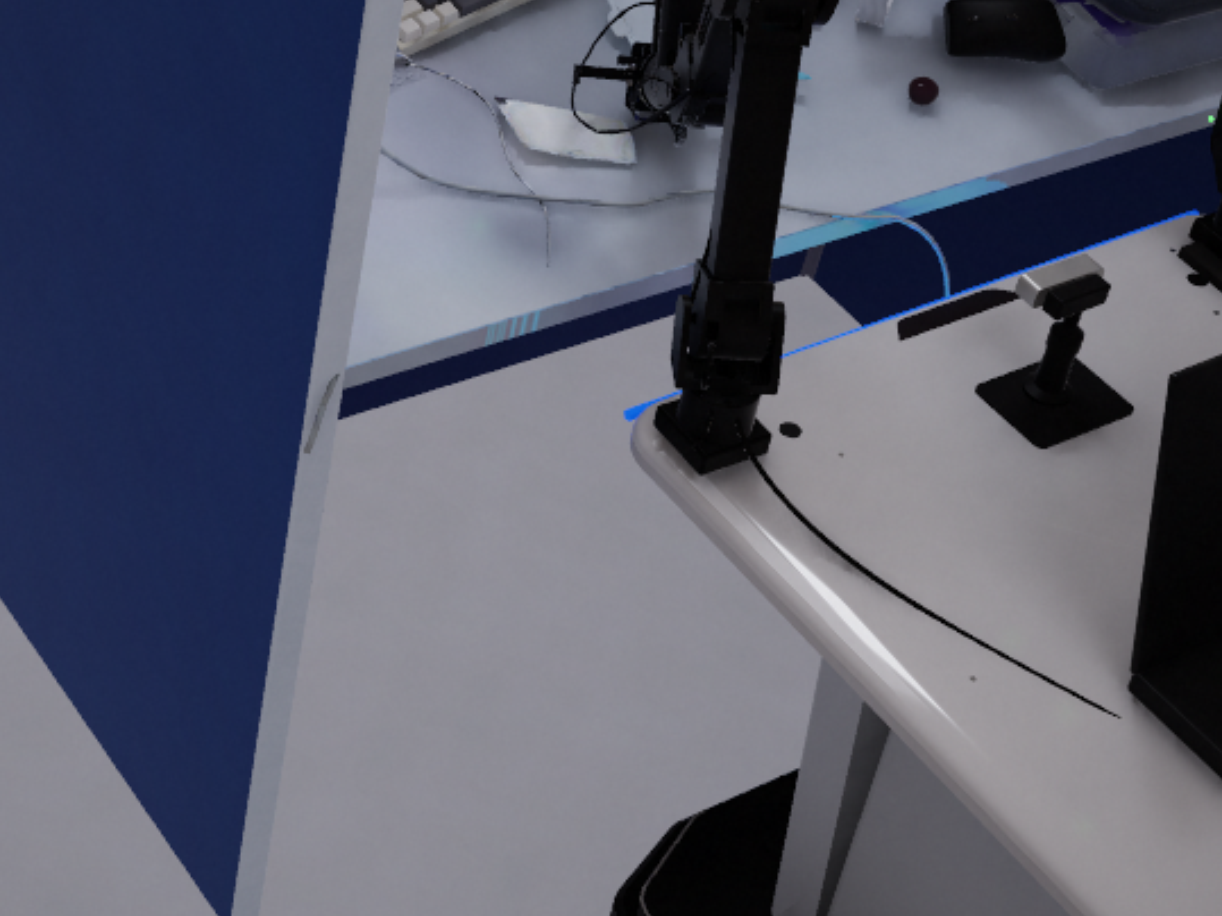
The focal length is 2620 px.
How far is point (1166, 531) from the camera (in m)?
1.861
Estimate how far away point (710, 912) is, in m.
2.521
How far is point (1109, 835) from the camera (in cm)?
182.3
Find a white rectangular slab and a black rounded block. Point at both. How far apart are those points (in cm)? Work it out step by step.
White rectangular slab: at (536, 123), depth ~ 235.3 cm
Black rounded block: at (1030, 28), depth ~ 251.6 cm
Difference in the image plane ~ 49.9 cm
Depth difference = 251.6 - 235.3 = 16.3 cm
Distance = sqrt(difference in the image plane**2 + depth difference**2) = sqrt(49.9**2 + 16.3**2) = 52.5 cm
